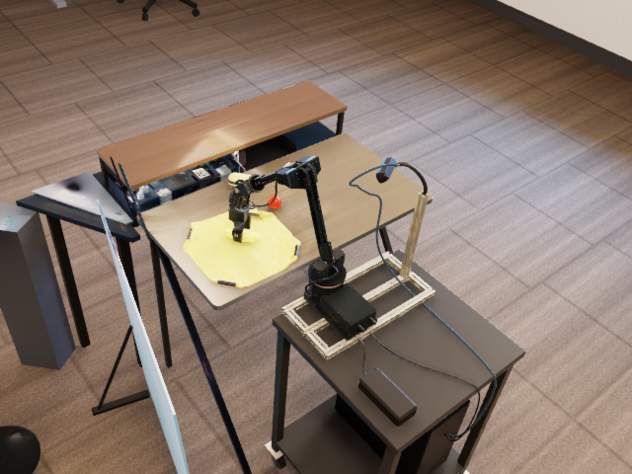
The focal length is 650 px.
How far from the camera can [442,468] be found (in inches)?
79.80

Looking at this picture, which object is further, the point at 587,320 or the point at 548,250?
the point at 548,250

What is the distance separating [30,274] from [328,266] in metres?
1.023

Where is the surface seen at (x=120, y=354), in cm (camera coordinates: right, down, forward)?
(-63.5, 38.1, 210.3)

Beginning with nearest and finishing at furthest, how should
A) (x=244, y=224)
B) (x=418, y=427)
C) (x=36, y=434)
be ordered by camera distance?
(x=418, y=427) → (x=244, y=224) → (x=36, y=434)

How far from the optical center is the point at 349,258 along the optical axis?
292.4 centimetres

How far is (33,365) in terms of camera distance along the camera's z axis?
236.5cm

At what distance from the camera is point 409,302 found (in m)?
1.731

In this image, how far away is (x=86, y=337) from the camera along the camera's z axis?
242.1 cm

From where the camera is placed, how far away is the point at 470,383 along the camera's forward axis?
1.569m

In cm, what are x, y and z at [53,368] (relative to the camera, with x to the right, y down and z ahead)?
(-95.9, 48.2, 236.1)

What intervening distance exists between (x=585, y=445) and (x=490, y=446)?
347 millimetres

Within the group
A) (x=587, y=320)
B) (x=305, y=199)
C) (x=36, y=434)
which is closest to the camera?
(x=305, y=199)

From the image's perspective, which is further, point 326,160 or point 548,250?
point 548,250

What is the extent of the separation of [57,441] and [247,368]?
2.263 feet

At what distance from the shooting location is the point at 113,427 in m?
2.210

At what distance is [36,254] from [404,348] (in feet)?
3.927

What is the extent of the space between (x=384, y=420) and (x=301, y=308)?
0.381 meters

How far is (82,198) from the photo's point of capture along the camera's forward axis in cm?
199.2

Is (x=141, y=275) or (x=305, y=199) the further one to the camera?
(x=141, y=275)

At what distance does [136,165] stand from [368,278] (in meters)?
0.766

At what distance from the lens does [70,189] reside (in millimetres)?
2023

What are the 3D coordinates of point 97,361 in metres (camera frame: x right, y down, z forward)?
(-0.814, 0.465, 2.404)
